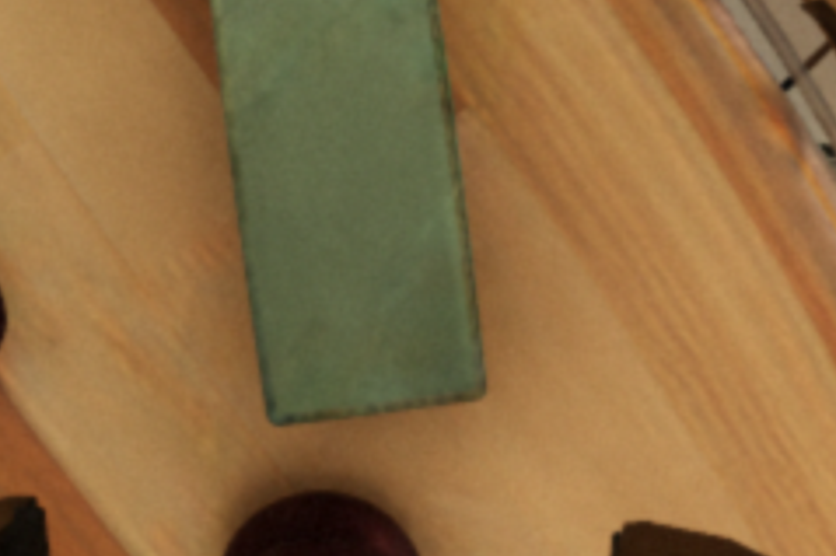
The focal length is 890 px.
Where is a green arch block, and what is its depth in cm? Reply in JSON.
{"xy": [337, 131], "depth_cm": 11.2}
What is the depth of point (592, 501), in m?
0.147
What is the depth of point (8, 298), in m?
0.143
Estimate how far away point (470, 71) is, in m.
0.139
